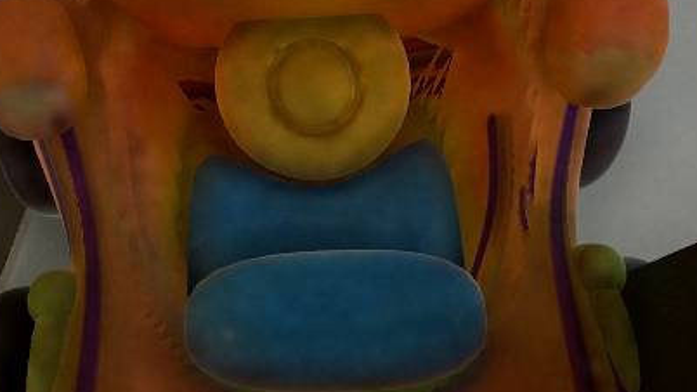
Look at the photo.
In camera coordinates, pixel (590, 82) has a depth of 7.0 cm.
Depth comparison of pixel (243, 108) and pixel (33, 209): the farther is pixel (33, 209).
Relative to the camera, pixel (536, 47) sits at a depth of 7.2 cm.
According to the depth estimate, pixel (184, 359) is 6.0 cm from the camera.
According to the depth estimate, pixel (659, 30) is 6.8 cm from the camera.
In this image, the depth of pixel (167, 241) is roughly 7.7 cm.
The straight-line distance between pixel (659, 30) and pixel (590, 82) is 0.8 cm.
